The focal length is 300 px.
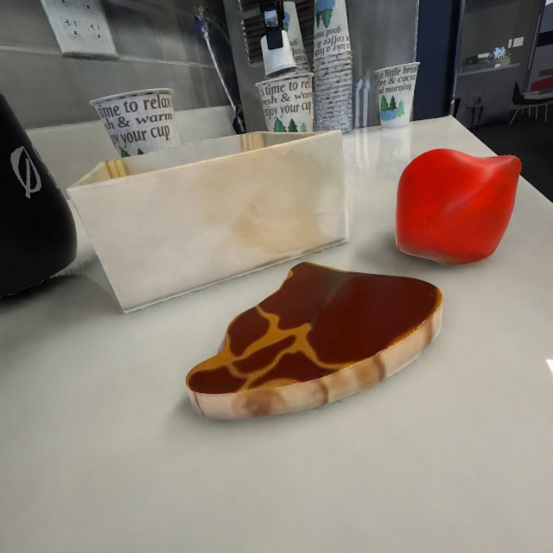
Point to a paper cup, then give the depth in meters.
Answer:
(403, 78), 0.628 meters

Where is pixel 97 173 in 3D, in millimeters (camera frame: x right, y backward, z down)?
(-107, -181, -61)

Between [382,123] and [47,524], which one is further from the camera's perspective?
[382,123]

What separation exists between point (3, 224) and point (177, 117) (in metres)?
0.672

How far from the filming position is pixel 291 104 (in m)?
0.439

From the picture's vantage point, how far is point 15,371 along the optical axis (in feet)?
0.419

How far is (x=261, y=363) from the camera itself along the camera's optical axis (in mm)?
93

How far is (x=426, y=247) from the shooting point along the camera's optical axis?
0.145 m

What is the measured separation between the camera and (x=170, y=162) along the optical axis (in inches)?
9.80

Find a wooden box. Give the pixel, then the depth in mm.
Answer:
(257,210), 159 mm

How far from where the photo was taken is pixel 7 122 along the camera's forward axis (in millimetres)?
162

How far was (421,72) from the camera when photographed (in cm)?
70.1

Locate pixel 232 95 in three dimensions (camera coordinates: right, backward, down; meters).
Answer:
(-0.137, -0.953, -0.568)

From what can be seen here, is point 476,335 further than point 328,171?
No

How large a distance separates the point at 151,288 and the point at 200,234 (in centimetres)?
3.7

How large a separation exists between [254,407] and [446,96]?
869mm

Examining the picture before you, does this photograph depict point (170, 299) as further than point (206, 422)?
Yes

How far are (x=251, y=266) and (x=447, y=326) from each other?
0.326 feet

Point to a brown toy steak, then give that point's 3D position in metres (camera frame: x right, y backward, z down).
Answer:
[262,368], at (-0.004, -0.091, 0.028)

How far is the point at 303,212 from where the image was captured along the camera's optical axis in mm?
170
